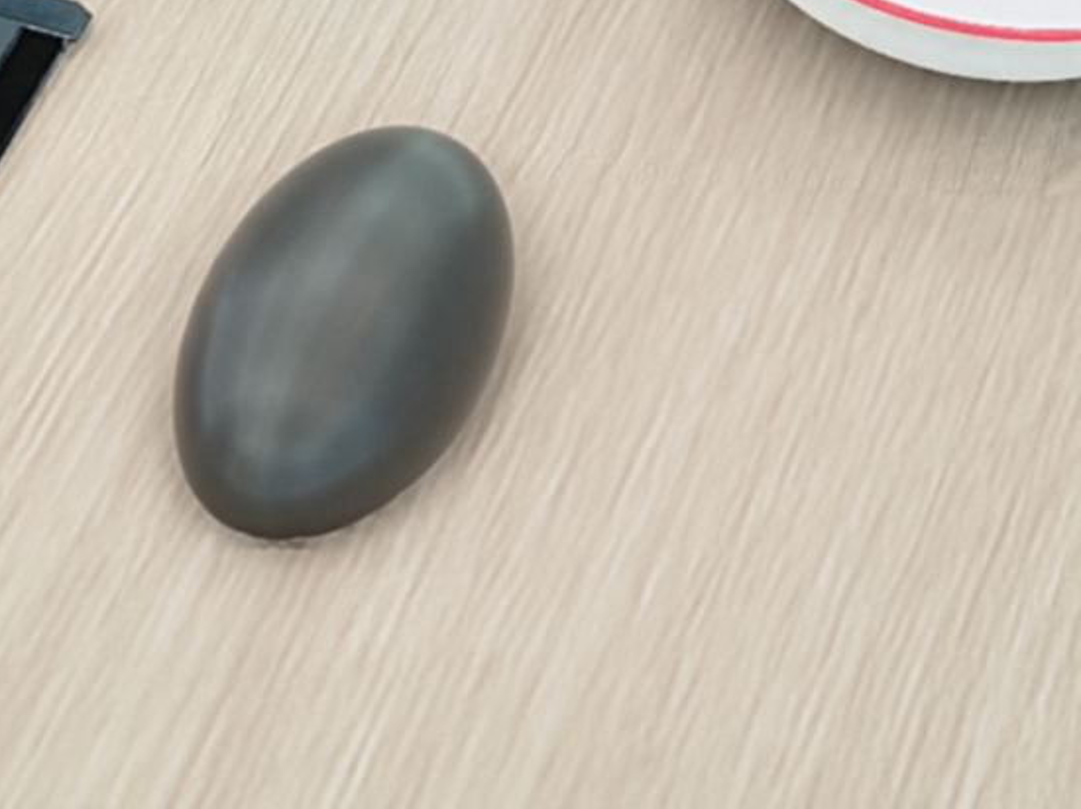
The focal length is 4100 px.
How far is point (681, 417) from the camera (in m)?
0.840
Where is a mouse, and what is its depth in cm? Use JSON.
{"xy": [392, 248], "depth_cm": 82.0}
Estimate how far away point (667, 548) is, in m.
0.816
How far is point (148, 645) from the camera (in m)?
0.791
